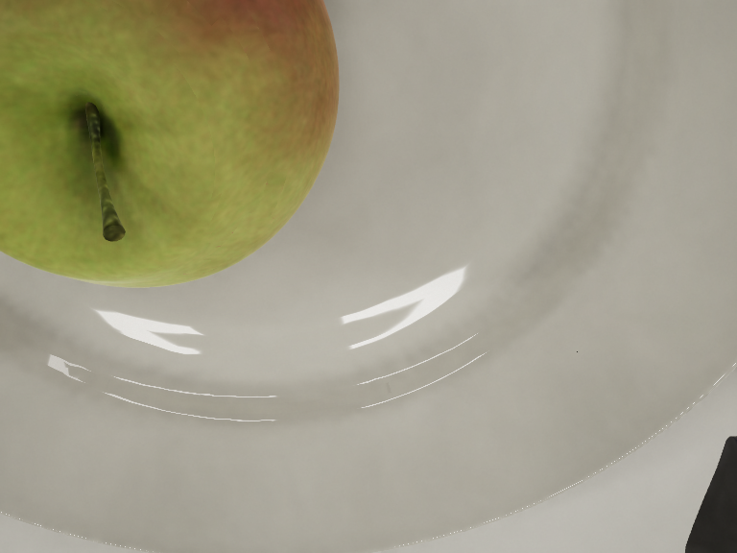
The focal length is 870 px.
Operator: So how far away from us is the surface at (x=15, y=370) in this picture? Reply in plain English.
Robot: That's 0.215 metres.
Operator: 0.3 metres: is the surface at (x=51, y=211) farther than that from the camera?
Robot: no
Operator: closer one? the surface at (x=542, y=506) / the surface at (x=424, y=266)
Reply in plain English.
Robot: The surface at (x=424, y=266), by the look of it.
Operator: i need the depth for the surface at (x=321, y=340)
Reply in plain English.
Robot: Around 0.221 metres.
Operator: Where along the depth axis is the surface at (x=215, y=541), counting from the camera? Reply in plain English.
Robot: Maybe 0.236 metres.
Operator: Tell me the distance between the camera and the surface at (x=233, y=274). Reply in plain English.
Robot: Approximately 0.209 metres.
